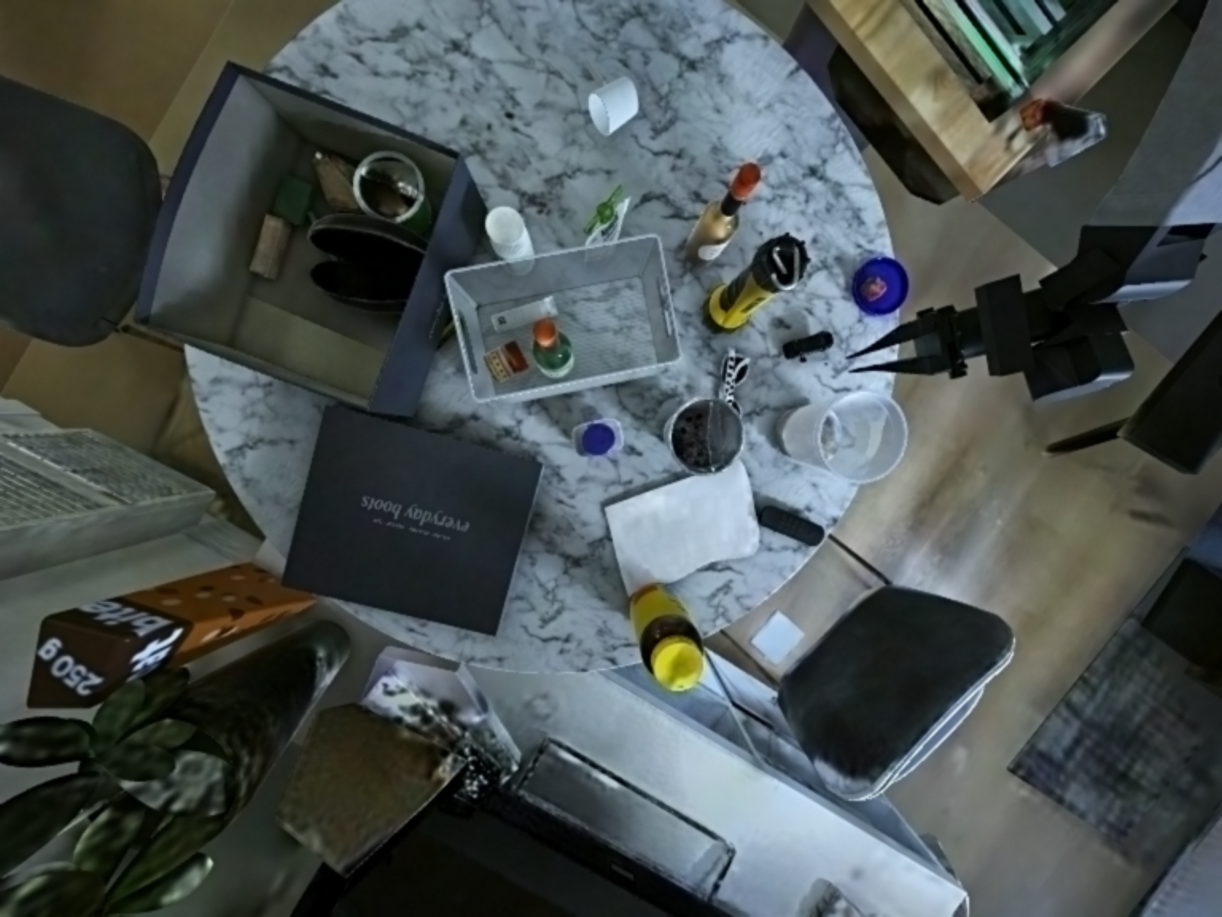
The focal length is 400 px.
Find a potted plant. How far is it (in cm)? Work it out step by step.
Position in the image: (150, 793)
Opposite edges: (142, 679), (207, 873)
Size in pixels = sqrt((207 - 142)**2 + (873 - 679)**2) = 205 px
Real size ~ 22.9 cm
Depth = focal length * real size / size in pixels = 400 * 22.9 / 205 = 44.7 cm
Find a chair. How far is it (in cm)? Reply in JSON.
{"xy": [917, 696], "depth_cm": 66.1}
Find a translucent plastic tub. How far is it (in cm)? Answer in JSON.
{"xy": [839, 443], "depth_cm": 59.8}
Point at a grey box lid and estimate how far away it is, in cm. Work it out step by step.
Position in the image: (430, 508)
Opposite edges: (304, 495), (521, 549)
Size in pixels = sqrt((521 - 304)**2 + (549 - 495)**2) = 224 px
Real size ~ 30.7 cm
Depth = focal length * real size / size in pixels = 400 * 30.7 / 224 = 54.8 cm
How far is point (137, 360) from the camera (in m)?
1.213
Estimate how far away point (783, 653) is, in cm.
144.3
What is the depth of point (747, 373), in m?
0.606
